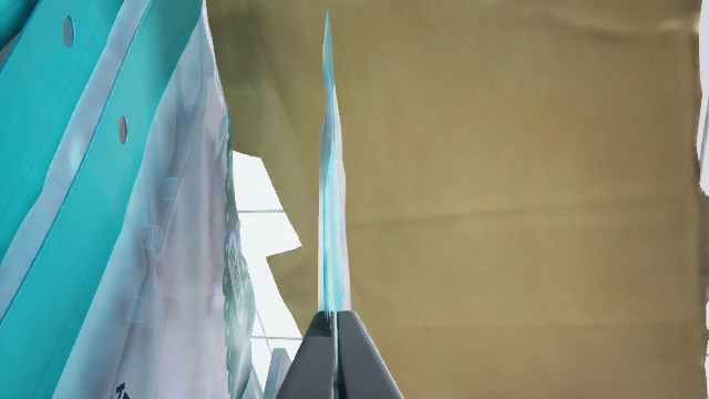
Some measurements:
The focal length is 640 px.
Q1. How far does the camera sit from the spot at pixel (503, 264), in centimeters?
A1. About 35.7 centimeters.

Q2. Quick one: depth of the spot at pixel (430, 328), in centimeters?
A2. About 40.4 centimeters.

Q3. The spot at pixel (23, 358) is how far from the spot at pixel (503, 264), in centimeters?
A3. About 27.6 centimeters.

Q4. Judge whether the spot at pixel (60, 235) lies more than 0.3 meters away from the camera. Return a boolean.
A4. False

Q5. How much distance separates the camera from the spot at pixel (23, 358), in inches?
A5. About 4.9 inches.

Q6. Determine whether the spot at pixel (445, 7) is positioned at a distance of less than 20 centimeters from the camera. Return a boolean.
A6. False

